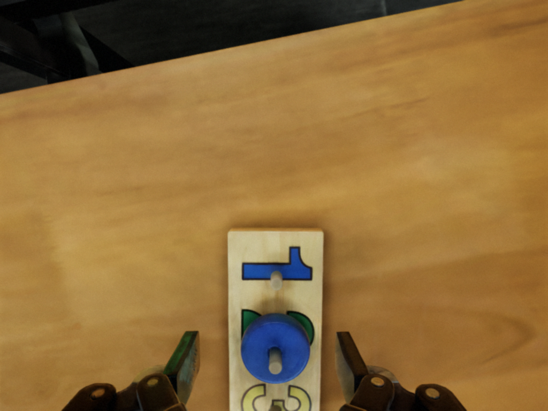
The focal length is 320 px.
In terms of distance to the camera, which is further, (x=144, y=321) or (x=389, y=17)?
(x=144, y=321)

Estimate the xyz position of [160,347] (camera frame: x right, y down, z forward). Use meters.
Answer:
(-0.070, 0.087, 0.195)

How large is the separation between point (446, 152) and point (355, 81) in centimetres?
6.6

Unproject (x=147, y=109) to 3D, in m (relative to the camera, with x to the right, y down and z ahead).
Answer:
(-0.071, -0.054, 0.179)

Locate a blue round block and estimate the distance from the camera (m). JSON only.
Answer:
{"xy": [256, 351], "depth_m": 0.171}

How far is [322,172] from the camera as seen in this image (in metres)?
0.182

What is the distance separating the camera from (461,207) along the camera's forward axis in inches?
7.25

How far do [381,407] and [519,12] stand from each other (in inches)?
8.22

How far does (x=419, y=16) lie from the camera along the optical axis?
0.565 feet

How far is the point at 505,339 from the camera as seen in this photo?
0.634 ft

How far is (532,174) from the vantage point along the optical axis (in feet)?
0.596

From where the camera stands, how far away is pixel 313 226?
0.186 m

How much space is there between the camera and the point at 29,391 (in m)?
0.199

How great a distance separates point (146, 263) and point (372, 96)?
0.532ft

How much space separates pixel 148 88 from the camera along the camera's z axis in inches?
6.98

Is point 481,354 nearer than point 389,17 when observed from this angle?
No

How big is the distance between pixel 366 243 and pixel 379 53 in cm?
10.7
